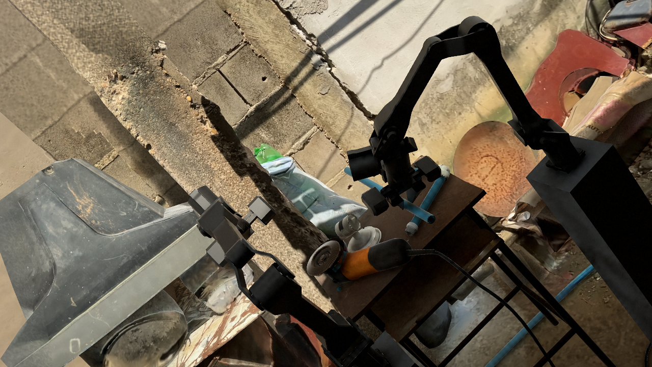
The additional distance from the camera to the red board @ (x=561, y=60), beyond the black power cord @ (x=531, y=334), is 4.3 ft.
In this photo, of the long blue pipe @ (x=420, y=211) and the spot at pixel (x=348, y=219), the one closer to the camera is the long blue pipe @ (x=420, y=211).
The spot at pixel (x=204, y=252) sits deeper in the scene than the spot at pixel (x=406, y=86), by 1.5 ft.
